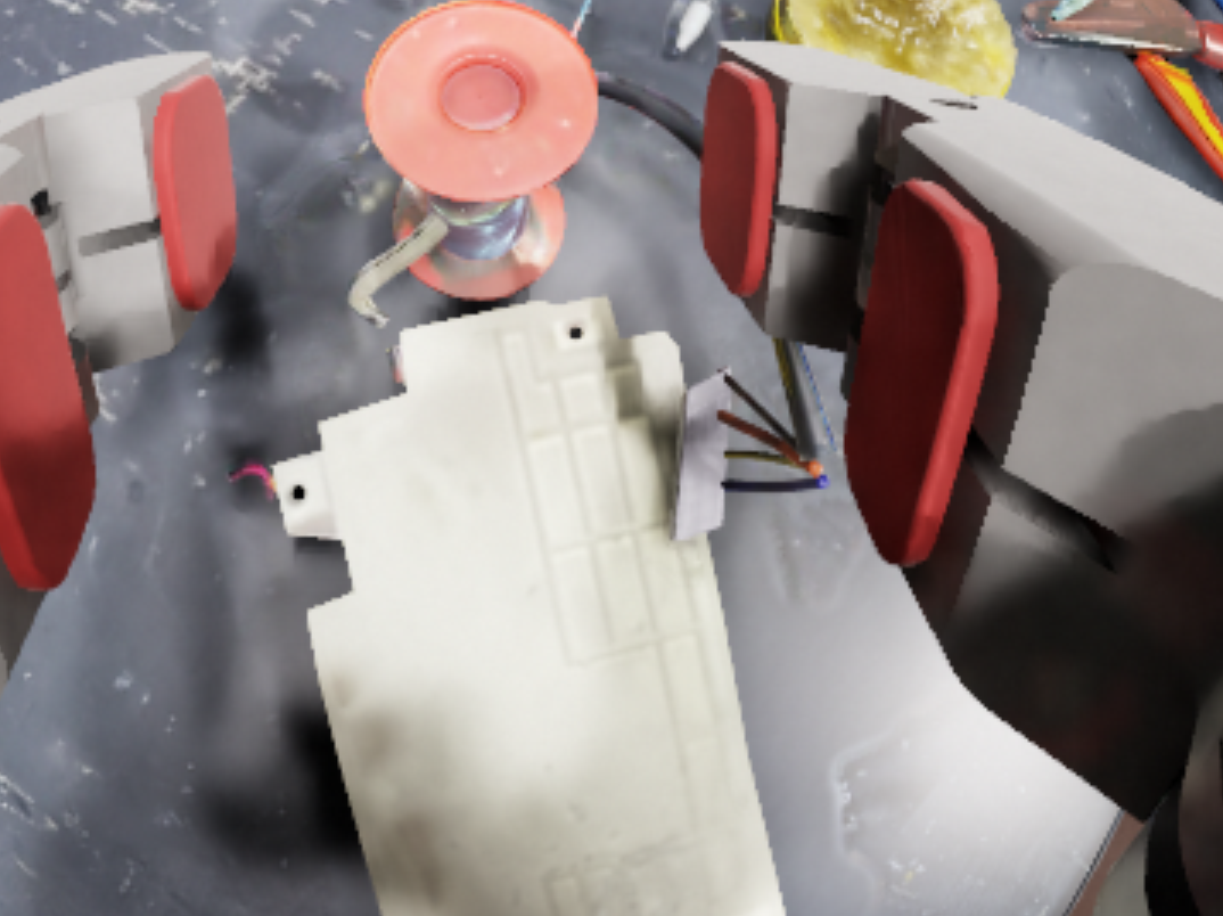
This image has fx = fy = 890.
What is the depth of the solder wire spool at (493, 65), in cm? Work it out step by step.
Physical size ≈ 4.2 cm
Edge pixels: (383, 46), (597, 83)
Size in the image = √((597 - 383)² + (83 - 46)²) = 217 px
Depth = focal length × physical size / size in the image = 890 × 4.2 / 217 = 17.2 cm
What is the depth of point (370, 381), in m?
0.218
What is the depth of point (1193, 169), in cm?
24.6
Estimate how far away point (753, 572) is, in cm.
21.3
